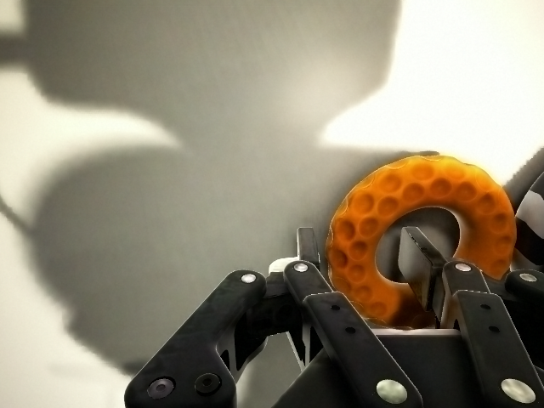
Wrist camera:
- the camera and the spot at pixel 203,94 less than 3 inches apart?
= no
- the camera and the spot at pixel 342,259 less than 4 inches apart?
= no
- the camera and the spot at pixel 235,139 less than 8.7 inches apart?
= yes
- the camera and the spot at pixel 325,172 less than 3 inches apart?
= no
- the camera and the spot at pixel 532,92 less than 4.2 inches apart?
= no
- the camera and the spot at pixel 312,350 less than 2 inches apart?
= no
